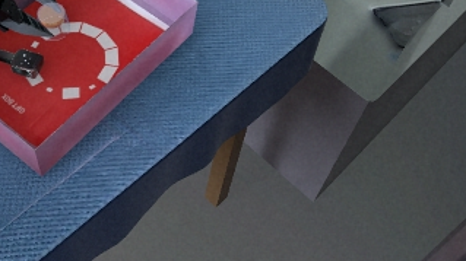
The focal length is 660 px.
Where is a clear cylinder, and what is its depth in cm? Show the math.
Location: (59, 26)
Endpoints: (48, 2), (58, 39)
Apparent size = sqrt((58 - 48)^2 + (39 - 2)^2) = 38 px
Real size ≈ 5.0 cm
Depth = focal length * real size / apparent size = 660 * 5.0 / 38 = 86.8 cm
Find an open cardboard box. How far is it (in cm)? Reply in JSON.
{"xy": [176, 10], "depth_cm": 99.5}
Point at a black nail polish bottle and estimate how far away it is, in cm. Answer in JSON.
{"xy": [35, 61], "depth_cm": 91.9}
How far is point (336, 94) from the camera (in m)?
1.34
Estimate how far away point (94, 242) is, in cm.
88.6
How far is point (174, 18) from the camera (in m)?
1.01
